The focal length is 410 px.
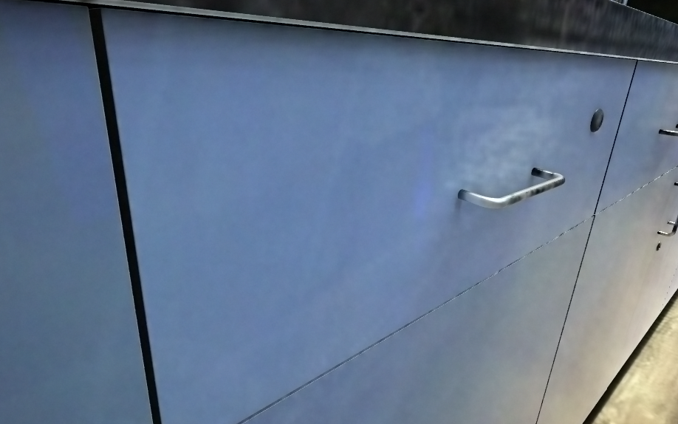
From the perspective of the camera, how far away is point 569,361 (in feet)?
2.001

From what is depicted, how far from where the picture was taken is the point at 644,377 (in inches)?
45.14

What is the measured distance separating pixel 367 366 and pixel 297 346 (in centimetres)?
6.4

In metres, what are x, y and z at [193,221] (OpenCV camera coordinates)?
(-0.051, 0.003, 0.149)

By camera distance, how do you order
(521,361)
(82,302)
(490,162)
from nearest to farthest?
(82,302) → (490,162) → (521,361)

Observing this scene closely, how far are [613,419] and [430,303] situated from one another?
3.490 ft

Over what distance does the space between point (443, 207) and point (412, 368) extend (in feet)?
0.387

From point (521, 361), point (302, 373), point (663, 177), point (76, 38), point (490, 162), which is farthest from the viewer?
point (663, 177)

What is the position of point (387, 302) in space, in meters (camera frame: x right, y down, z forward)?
(0.029, 0.053, 0.244)

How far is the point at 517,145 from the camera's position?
291 millimetres

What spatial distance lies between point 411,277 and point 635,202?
516 millimetres

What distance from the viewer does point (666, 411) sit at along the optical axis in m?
1.034

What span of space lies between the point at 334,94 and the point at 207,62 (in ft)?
0.180

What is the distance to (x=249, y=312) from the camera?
7.02 inches

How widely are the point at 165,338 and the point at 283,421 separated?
0.299ft

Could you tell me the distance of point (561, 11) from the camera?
0.256 meters

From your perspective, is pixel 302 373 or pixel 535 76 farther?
pixel 535 76

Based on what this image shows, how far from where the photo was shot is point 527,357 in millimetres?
462

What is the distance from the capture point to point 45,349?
131 millimetres

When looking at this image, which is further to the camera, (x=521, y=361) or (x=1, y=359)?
(x=521, y=361)

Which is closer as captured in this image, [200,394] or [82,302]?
[82,302]

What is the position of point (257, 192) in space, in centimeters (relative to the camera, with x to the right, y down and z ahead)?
(-3.1, -0.8, 16.2)

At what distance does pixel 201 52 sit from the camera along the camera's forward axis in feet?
0.434
